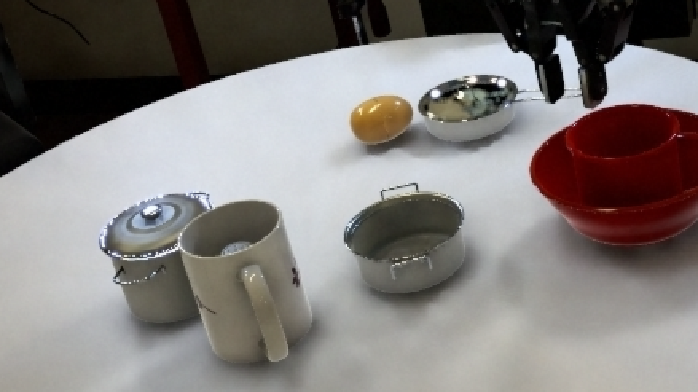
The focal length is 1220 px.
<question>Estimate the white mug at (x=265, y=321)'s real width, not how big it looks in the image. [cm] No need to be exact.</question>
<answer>Approx. 8 cm.</answer>
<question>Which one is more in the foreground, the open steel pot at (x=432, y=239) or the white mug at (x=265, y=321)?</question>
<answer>The white mug.</answer>
